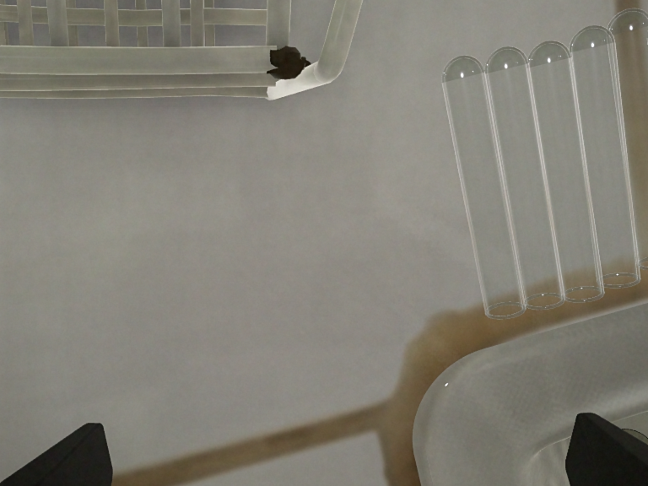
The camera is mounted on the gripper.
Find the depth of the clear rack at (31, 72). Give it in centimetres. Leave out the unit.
8.0

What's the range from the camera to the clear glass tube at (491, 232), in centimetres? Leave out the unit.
15.5

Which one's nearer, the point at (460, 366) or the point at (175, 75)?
point at (175, 75)

